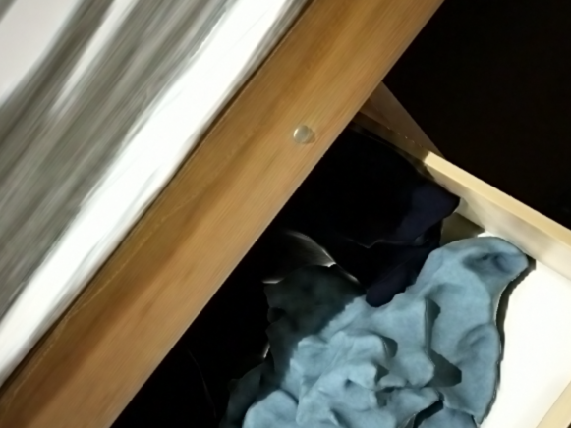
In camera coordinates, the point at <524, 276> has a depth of 37.5 inches.
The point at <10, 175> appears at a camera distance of 24.6 inches.
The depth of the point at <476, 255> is 36.7 inches.
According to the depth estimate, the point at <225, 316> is 39.9 inches from the camera.
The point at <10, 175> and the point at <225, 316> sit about 16.7 inches from each other.
